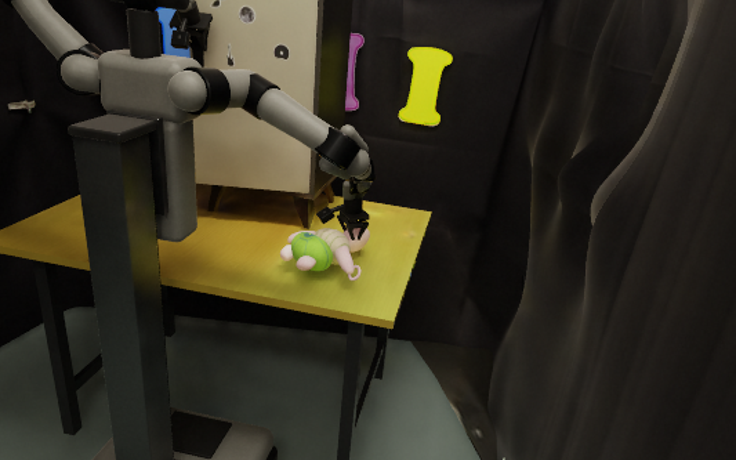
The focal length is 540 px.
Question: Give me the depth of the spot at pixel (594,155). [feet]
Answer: ~5 ft

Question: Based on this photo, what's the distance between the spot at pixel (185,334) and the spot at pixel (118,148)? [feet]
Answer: ~5 ft

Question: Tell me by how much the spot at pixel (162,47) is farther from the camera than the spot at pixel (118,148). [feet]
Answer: ~4 ft

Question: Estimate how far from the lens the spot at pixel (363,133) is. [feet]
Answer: ~7 ft

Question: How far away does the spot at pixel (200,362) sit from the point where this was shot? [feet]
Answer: ~8 ft

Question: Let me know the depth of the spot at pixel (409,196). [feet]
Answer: ~8 ft

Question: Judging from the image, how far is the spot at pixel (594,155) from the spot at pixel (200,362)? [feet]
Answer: ~6 ft

